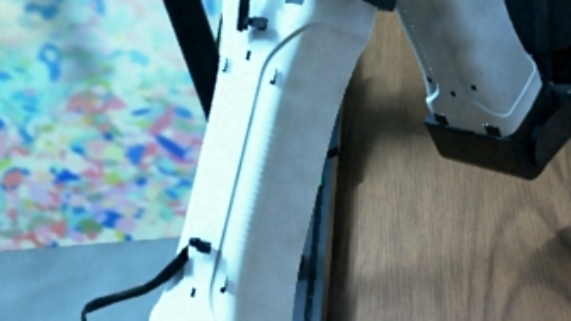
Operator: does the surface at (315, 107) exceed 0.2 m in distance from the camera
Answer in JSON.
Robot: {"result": true}
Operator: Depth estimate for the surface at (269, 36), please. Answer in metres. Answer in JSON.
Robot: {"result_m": 0.371}
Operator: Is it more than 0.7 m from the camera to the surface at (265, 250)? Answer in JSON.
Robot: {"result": false}
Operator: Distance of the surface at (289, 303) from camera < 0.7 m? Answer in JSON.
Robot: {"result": true}
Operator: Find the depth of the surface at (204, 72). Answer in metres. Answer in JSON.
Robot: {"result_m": 0.551}
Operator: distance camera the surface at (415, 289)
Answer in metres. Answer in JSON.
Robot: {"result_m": 0.657}
